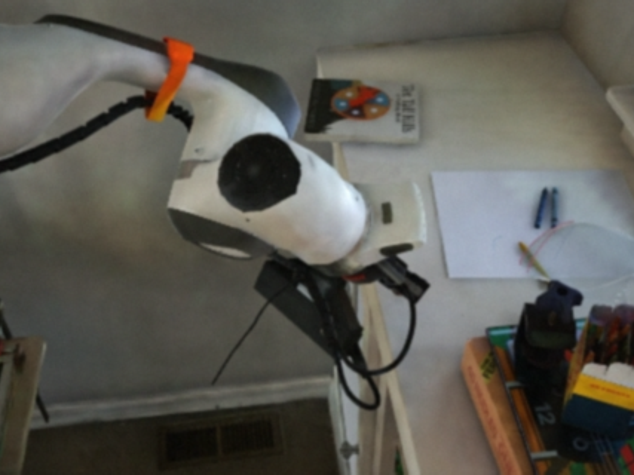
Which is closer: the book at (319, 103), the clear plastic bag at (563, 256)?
the clear plastic bag

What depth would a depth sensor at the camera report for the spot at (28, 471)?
1.92 metres

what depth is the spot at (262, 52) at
1.34 metres

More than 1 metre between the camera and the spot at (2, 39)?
no

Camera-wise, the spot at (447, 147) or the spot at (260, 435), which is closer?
the spot at (447, 147)

